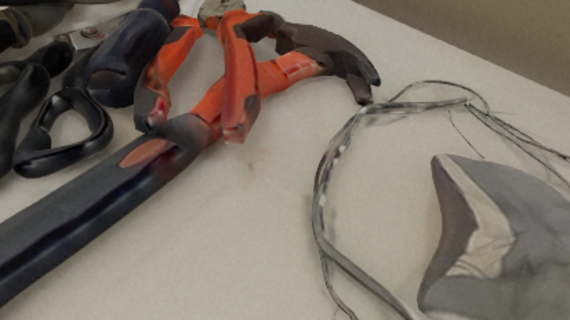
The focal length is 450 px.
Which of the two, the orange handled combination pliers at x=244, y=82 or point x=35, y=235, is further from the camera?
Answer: The orange handled combination pliers at x=244, y=82
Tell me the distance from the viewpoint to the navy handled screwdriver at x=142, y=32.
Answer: 0.250 metres
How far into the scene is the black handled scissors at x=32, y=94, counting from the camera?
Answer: 0.227 metres
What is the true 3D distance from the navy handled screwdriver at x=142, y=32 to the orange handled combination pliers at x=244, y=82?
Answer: 0.071 metres
